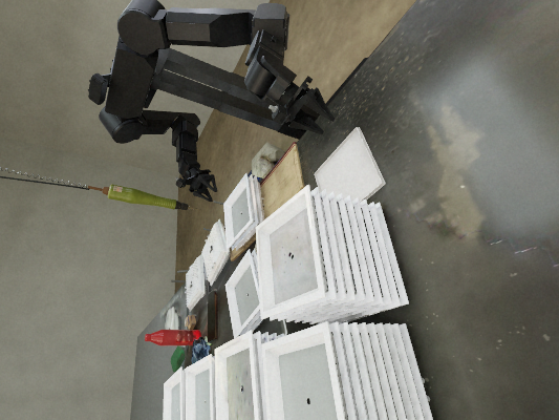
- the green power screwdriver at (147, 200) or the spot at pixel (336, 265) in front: spot at pixel (336, 265)
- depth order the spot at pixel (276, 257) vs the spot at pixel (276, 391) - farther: spot at pixel (276, 257)
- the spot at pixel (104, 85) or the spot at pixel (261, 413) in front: spot at pixel (261, 413)
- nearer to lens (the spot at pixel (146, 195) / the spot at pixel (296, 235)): spot at pixel (296, 235)
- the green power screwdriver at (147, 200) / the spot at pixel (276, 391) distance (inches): 26
